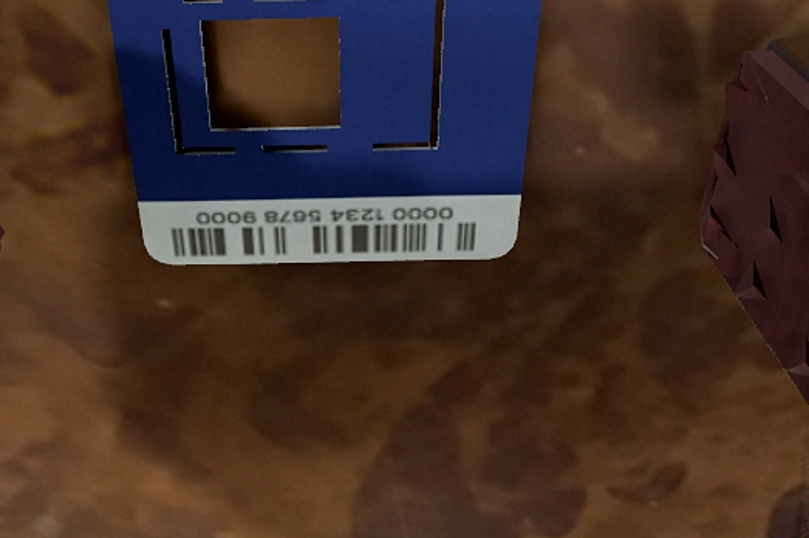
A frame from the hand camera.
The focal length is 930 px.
Query: What's the distance from the claw tips to the blue chip card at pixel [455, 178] in inches?
Result: Approximately 1.3 inches.
Query: Are you pointing at the spot at pixel [543, 220] closely enough that the miss is under 0.6 inches? Return a boolean.
Result: False
Query: How far does the spot at pixel [622, 350] sit from the gripper fingertips in inches?
Result: Approximately 2.5 inches.
Query: how far do the fingers have to go forward to get to the spot at pixel [543, 220]
Report lengths in inches.
Result: Approximately 1.1 inches.
